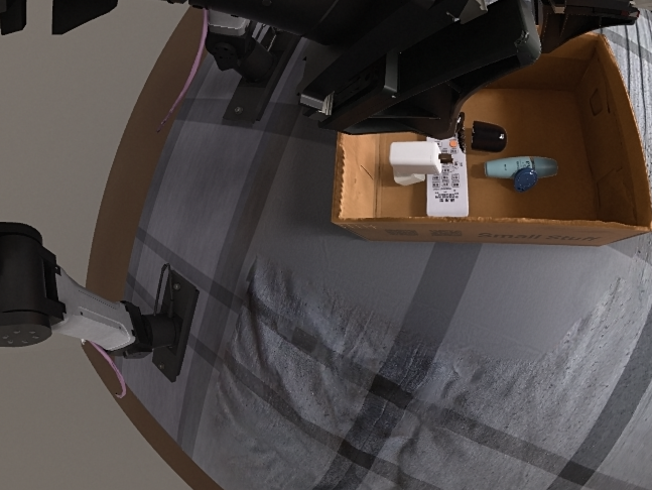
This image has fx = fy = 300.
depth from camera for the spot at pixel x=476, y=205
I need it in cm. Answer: 31.8 centimeters.
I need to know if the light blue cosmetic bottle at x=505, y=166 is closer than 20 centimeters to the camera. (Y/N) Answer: N.
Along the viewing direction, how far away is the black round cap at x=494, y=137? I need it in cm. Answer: 28.2 centimeters.
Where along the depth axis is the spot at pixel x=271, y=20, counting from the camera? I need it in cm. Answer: 8.0 centimeters.
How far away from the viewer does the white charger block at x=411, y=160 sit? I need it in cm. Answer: 28.3 centimeters.
